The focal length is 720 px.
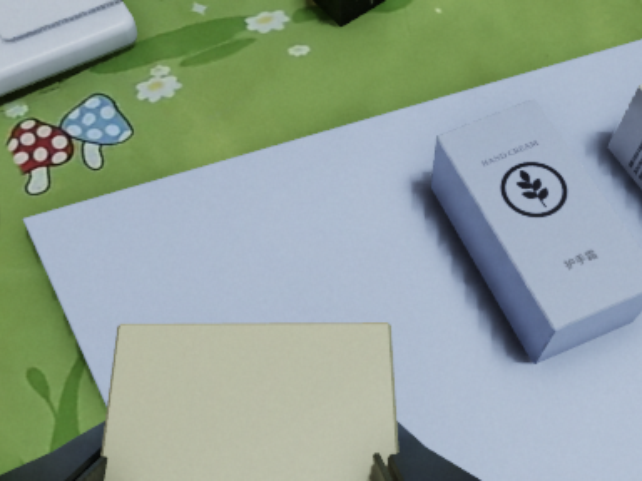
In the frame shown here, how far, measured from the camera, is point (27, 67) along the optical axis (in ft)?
1.08

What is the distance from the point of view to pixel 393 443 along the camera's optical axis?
121 mm

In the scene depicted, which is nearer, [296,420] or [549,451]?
[296,420]

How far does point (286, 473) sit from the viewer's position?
4.68 inches

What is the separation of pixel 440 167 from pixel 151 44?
16.8 cm

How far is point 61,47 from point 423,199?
18.2 cm

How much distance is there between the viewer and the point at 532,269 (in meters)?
0.23

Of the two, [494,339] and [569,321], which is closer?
[569,321]

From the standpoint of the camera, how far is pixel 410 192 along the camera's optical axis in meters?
0.29

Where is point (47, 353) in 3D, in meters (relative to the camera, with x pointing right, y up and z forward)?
(-0.107, -0.044, 0.281)

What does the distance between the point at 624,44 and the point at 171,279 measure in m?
0.23

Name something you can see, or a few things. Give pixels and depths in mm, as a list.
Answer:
- white box (510, 182): 250 mm

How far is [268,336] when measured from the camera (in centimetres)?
13.0

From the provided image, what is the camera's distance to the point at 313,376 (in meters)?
0.13

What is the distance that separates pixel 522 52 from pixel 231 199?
0.15 m

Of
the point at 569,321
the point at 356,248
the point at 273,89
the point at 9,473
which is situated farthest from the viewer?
the point at 273,89

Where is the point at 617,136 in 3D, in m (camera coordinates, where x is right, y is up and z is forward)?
(0.117, 0.041, 0.285)

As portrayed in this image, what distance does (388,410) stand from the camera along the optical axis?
124 mm
